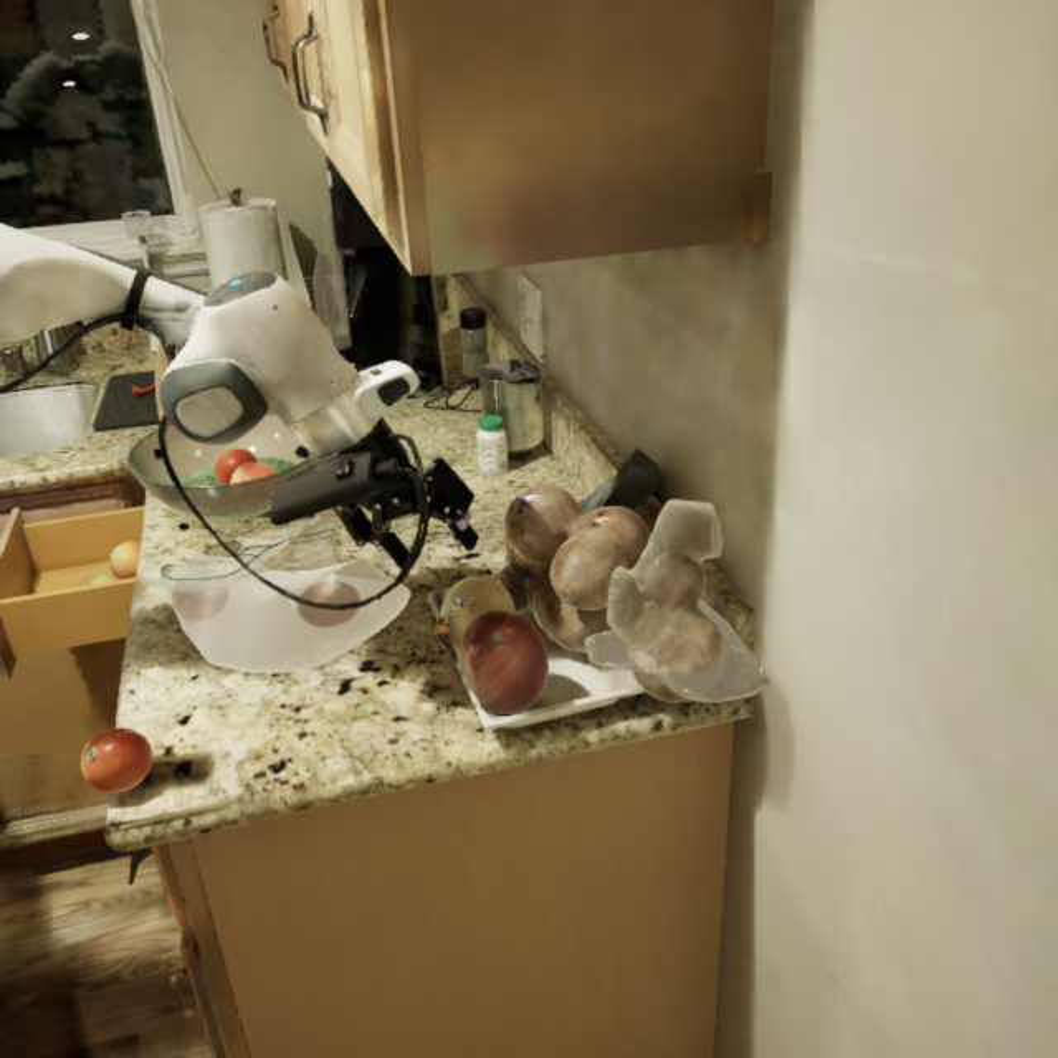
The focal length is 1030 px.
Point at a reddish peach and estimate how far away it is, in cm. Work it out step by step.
Location: (129, 754)
Opposite edges: (116, 727), (116, 791)
Apparent size = 791 − 727 = 64 px
Real size ≈ 6.1 cm
Depth = focal length × real size / apparent size = 1030 × 6.1 / 64 = 98.2 cm
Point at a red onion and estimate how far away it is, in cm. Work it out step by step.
Location: (495, 638)
Opposite edges: (481, 615), (527, 707)
Apparent size = √((527 − 481)² + (707 − 615)²) = 103 px
Real size ≈ 10.3 cm
Depth = focal length × real size / apparent size = 1030 × 10.3 / 103 = 103.0 cm
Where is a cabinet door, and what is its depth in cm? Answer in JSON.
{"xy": [374, 181], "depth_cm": 82.9}
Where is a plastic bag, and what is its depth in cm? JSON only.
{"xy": [640, 597], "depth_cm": 98.9}
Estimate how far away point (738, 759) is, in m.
1.163
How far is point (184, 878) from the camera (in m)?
1.049
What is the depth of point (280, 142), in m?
2.160
